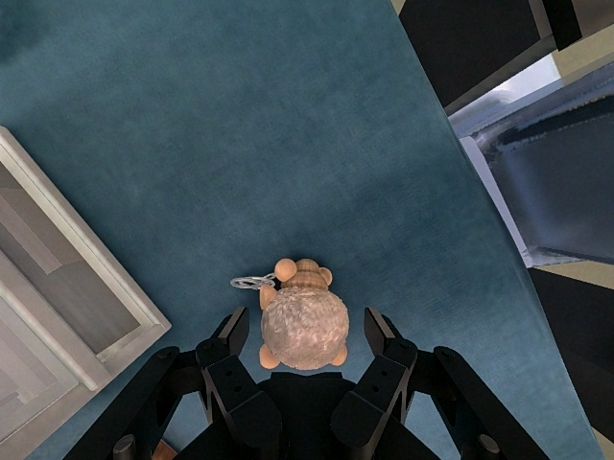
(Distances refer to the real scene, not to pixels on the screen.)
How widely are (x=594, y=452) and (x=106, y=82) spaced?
1.873 feet

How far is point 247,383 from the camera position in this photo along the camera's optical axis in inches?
2.98

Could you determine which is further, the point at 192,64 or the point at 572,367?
the point at 572,367

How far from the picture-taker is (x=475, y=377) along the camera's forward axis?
85 millimetres

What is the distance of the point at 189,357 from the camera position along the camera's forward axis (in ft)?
0.33

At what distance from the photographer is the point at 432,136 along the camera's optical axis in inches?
6.62

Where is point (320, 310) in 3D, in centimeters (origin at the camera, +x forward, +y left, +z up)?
(12.7, -0.9, -5.1)

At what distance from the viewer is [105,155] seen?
0.555ft

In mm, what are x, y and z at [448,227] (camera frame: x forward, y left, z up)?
(177, -124, 2)

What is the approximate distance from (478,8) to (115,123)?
1.121 ft

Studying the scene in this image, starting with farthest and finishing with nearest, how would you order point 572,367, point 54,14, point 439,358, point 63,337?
point 572,367 > point 54,14 > point 63,337 > point 439,358

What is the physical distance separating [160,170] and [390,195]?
19.7 centimetres

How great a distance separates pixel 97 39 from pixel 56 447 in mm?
380

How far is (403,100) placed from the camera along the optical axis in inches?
6.49

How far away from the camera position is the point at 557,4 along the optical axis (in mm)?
152

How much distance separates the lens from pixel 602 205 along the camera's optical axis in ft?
0.73

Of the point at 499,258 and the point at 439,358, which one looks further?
the point at 499,258
